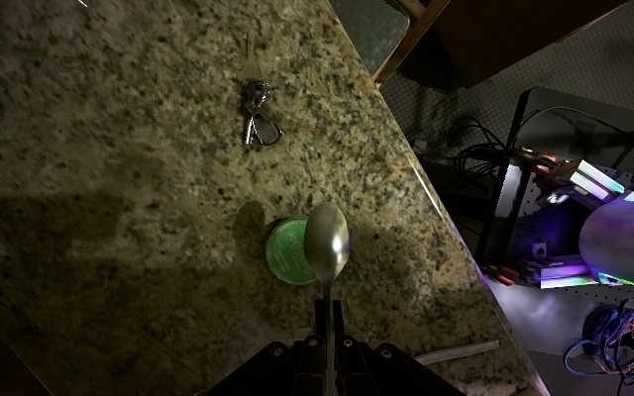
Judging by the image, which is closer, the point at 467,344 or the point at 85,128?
the point at 85,128

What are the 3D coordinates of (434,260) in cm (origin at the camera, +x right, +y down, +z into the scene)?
(13.4, 7.2, 23.9)

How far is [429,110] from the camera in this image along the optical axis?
1.17m

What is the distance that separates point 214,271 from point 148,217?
0.299ft

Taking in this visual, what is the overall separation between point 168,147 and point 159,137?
1.3 centimetres

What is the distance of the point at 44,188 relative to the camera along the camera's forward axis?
21.7cm

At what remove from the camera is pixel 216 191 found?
22.4cm

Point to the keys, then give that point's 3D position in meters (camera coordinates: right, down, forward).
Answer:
(269, 126), at (-0.047, -0.072, 0.211)

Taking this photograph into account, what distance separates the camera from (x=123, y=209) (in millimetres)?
222

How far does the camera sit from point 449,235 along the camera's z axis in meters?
0.24

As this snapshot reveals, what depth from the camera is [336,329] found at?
0.401 feet

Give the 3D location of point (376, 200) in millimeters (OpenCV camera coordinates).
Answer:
(66, 3, 230)

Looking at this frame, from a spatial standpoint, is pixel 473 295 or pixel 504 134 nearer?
pixel 473 295

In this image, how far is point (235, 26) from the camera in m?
0.21

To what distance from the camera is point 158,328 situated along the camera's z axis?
23.6 centimetres

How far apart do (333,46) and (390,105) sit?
3.574 ft

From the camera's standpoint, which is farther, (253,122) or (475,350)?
(475,350)

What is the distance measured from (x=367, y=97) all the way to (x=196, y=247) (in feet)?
0.80
